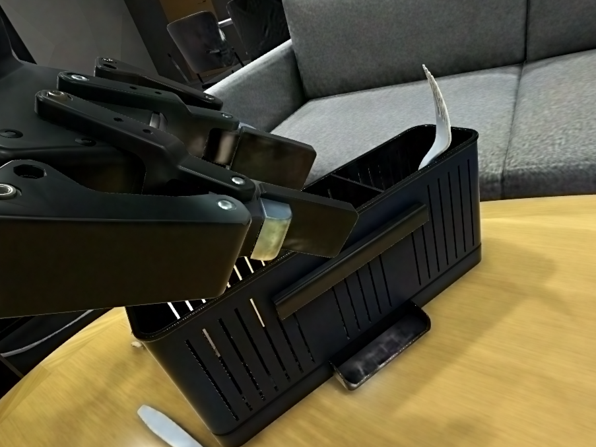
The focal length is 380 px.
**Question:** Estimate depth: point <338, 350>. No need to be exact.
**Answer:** 26 cm

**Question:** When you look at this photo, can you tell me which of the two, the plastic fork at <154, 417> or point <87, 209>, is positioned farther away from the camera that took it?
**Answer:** The plastic fork at <154, 417>

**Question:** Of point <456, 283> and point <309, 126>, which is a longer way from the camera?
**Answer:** Point <309, 126>

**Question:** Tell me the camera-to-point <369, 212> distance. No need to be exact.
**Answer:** 23 cm

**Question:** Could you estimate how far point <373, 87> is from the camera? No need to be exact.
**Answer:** 128 cm

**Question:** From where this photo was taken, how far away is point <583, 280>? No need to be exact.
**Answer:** 28 cm

